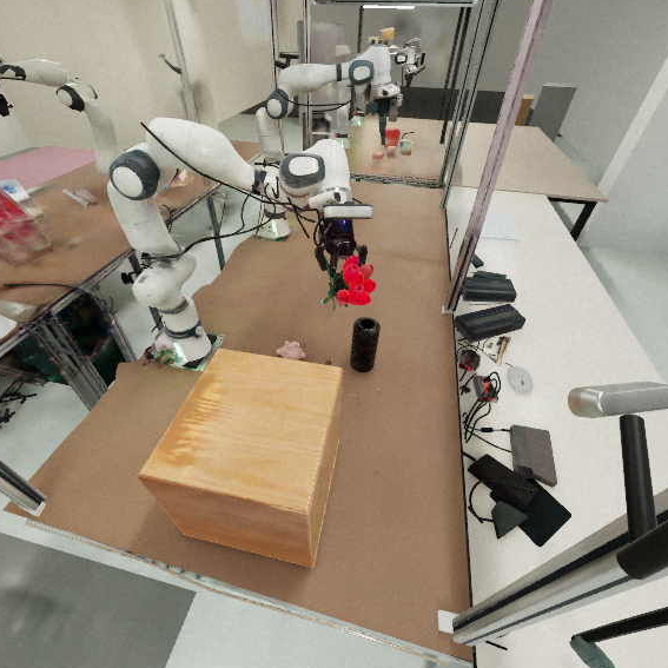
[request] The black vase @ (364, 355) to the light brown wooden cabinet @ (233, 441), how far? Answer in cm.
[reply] 62.4
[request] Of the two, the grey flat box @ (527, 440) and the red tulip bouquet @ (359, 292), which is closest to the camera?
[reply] red tulip bouquet
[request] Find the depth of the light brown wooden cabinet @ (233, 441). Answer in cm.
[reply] 69.5
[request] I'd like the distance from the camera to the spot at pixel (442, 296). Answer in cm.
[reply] 165.6
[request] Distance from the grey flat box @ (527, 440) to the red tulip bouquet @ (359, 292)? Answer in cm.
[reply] 74.1
